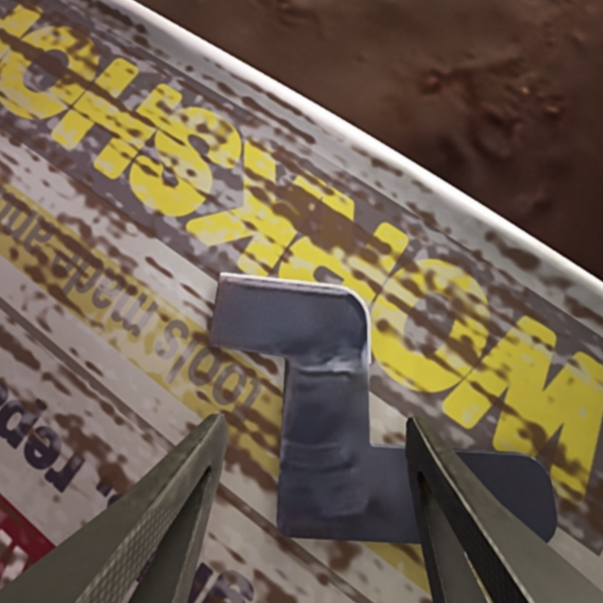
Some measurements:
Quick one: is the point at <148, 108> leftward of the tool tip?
Yes
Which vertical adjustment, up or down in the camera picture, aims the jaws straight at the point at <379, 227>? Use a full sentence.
For pointing at the point at <379, 227>, the required shift in the wrist image is up.
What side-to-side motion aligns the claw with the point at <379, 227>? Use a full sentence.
The side-to-side move that centers the gripper on the point at <379, 227> is 2.9 centimetres right.
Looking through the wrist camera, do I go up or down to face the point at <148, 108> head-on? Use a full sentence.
Aiming the end effector at the point at <148, 108> requires, in the camera image, a move up.
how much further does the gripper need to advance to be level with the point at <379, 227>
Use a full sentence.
Along the gripper's pointing direction, the point at <379, 227> lies ahead of the fingertips by 6.3 centimetres.
